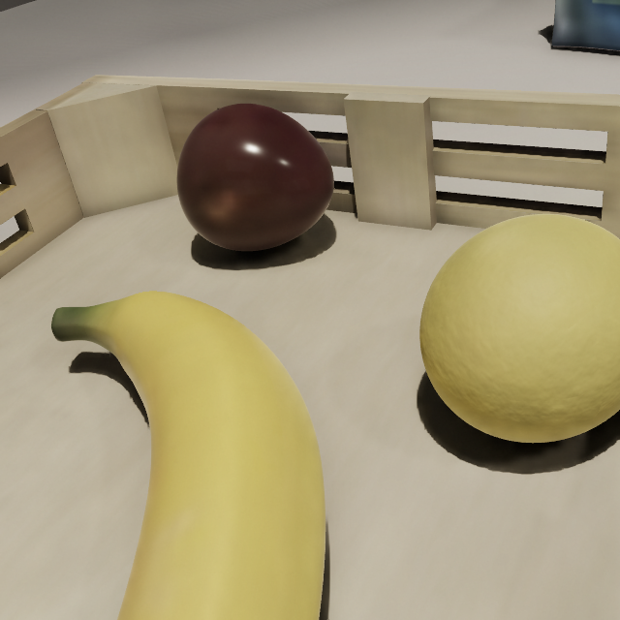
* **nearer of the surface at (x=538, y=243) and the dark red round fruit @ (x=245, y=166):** the surface at (x=538, y=243)
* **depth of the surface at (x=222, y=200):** 26.0 cm
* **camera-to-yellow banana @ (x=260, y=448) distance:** 15.5 cm
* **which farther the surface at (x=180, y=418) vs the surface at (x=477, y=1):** the surface at (x=477, y=1)
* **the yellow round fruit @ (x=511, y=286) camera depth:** 16.9 cm
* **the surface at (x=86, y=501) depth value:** 20.0 cm
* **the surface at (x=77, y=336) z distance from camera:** 23.1 cm
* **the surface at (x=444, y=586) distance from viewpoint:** 16.6 cm
